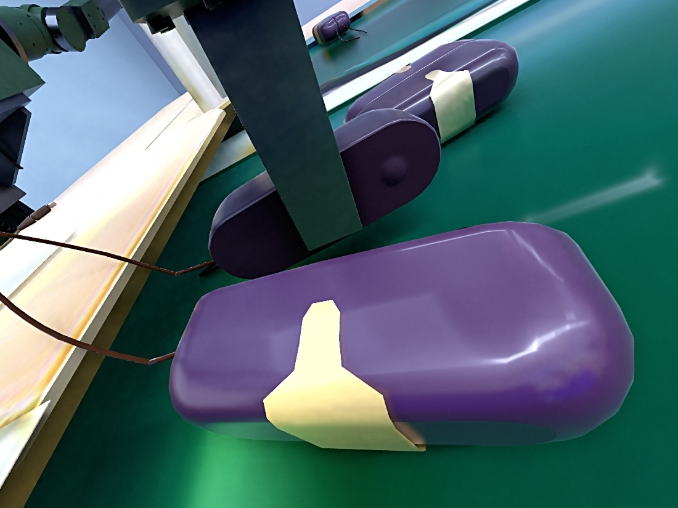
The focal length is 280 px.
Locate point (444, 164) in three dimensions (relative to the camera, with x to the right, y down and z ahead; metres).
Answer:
(0.061, -0.052, 0.169)

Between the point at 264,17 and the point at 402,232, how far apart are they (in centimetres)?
10.4

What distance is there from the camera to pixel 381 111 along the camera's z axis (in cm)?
11.2

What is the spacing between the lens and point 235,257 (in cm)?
11.7

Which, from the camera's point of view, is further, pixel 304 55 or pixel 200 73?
pixel 200 73

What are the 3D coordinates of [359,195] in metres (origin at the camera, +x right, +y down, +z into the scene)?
(0.008, -0.023, 0.114)

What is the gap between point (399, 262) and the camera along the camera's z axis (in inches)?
2.25

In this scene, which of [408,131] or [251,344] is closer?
[251,344]

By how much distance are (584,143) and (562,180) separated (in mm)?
26

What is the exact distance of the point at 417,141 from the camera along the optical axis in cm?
10.7

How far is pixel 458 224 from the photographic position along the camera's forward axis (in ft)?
0.44

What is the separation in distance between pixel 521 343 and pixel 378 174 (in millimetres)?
83

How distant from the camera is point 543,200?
123 mm

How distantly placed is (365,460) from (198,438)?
0.07 metres

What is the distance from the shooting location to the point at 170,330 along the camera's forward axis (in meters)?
0.18

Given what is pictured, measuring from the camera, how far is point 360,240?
156 mm

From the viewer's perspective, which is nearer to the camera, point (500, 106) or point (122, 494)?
point (122, 494)

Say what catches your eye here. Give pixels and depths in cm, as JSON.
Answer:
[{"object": "purple plastic gadget", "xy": [444, 337], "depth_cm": 4.5}, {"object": "white post", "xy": [171, 40], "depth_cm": 31.2}]
